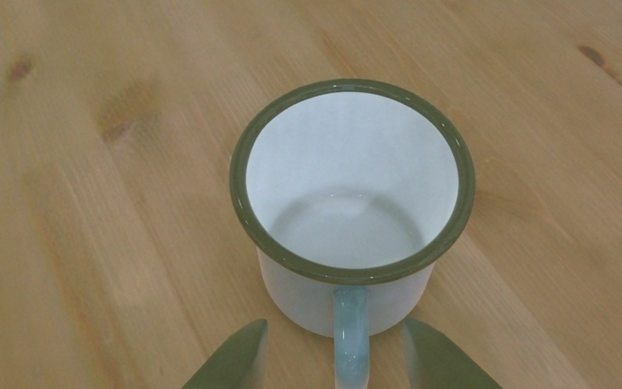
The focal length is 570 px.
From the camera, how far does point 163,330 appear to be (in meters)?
0.260

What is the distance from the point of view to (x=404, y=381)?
0.809 feet

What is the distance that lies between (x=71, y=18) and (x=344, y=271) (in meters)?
0.289

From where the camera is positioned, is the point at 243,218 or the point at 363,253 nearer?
the point at 243,218

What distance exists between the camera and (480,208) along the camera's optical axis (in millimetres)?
292

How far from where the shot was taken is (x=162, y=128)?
0.323 metres

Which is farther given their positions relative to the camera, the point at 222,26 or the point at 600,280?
the point at 222,26

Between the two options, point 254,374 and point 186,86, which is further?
point 186,86

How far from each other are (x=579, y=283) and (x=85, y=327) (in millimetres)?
233

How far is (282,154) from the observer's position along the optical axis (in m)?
0.249

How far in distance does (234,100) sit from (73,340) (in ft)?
0.514

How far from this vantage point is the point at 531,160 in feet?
1.009

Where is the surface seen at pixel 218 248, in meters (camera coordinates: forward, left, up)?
(0.282, 0.046, -0.027)

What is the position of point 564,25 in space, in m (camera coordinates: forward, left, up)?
(0.363, -0.163, 0.108)

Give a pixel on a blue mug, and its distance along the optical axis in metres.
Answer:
[345,224], 0.286 metres

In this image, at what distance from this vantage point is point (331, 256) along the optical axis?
0.277 meters

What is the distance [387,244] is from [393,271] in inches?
3.71

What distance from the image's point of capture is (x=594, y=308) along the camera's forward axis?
26.3cm
